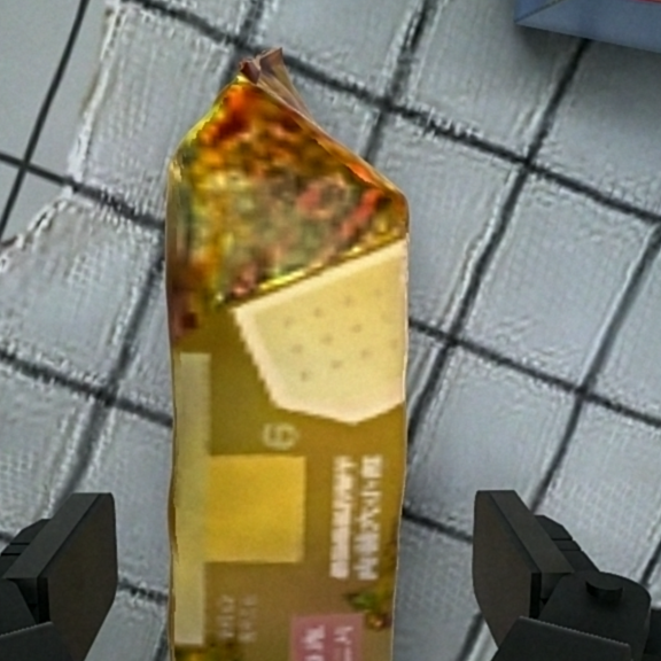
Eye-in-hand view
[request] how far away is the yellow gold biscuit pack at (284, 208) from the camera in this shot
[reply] 13.9 cm
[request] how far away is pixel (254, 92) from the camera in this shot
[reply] 14.0 cm
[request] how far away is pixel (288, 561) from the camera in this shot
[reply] 15.1 cm
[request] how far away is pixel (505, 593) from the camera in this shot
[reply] 12.7 cm
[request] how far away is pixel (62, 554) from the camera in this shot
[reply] 11.8 cm
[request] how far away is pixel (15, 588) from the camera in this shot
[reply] 10.6 cm
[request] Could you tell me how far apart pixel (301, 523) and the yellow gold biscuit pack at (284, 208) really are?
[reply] 6.0 cm
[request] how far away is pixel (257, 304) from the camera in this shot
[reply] 14.1 cm
